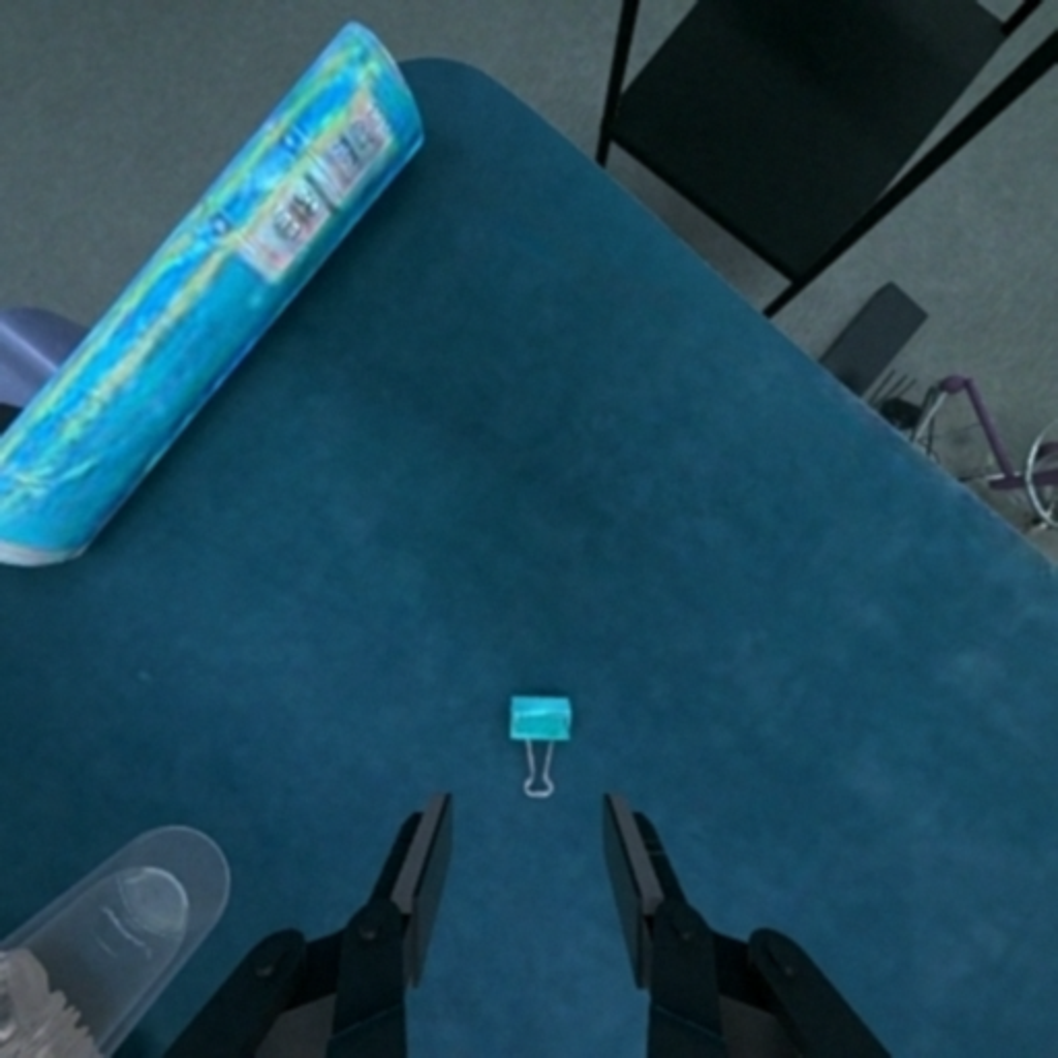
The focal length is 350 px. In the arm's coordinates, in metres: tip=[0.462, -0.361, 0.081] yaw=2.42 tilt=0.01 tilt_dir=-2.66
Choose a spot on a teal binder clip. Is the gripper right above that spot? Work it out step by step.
Teal binder clip: at (527, 711)
Where the gripper would land: (527, 718)
Offset right in the image ≈ 0.000 m
Offset up in the image ≈ 0.005 m
Image right, in the arm's axes = (cos(yaw), sin(yaw)) = (cos(2.42), sin(2.42)) = (-0.751, 0.661)
Image up, in the arm's axes = (-sin(yaw), cos(yaw)) = (-0.661, -0.751)
Move = offset right × image right + offset up × image up = 0.000 × (-0.751, 0.661) + 0.005 × (-0.661, -0.751) = (-0.003, -0.004) m
New position = tip + move = (0.462, -0.361) + (-0.003, -0.004) = (0.459, -0.365) m
Distance to move = √((-0.003)² + (-0.004)²) = 0.005 m
Lined up (within 0.02 m)? 0.005 < 0.02, so yes
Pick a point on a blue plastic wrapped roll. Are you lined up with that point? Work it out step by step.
Blue plastic wrapped roll: at (304, 176)
Where the gripper would land: (527, 718)
Offset right in the image ≈ -0.106 m
Offset up in the image ≈ 0.267 m
Image right, in the arm's axes = (cos(yaw), sin(yaw)) = (cos(2.42), sin(2.42)) = (-0.751, 0.661)
Image up, in the arm's axes = (-sin(yaw), cos(yaw)) = (-0.661, -0.751)
Move = offset right × image right + offset up × image up = -0.106 × (-0.751, 0.661) + 0.267 × (-0.661, -0.751) = (-0.097, -0.271) m
New position = tip + move = (0.462, -0.361) + (-0.097, -0.271) = (0.365, -0.632) m
Distance to move = √((-0.097)² + (-0.271)²) = 0.288 m
Lined up (within 0.02 m)? 0.288 ≥ 0.02, so no
